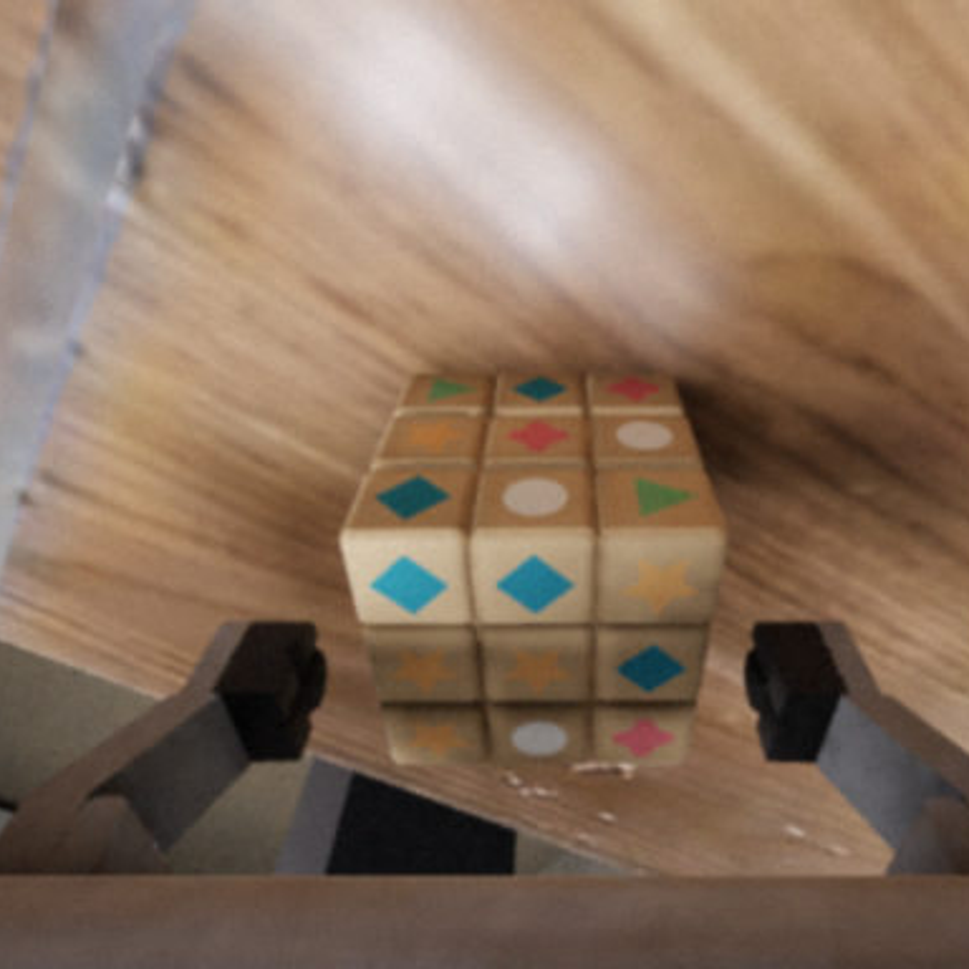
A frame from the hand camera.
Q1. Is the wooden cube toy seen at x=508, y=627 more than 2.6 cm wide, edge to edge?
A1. yes

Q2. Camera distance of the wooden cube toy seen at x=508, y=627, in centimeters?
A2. That's 10.3 cm.

